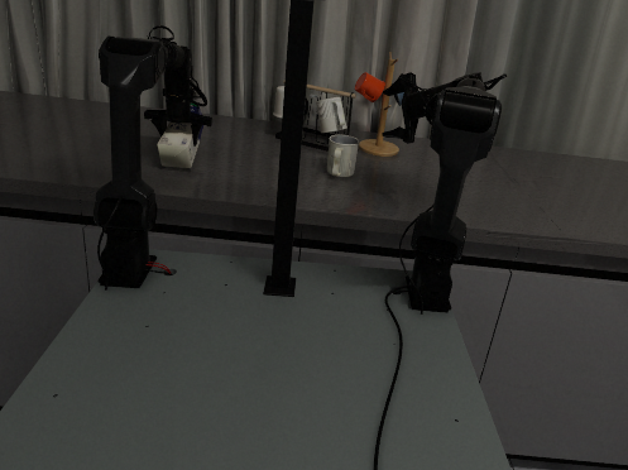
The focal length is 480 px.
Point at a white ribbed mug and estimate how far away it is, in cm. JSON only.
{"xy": [329, 114], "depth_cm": 141.1}
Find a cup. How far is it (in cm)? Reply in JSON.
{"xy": [340, 167], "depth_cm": 127.9}
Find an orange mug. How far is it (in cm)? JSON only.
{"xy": [374, 89], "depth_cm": 143.7}
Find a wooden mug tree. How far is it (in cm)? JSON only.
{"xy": [377, 149], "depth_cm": 150.1}
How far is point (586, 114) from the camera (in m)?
1.70
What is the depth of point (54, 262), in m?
1.19
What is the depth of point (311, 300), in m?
0.92
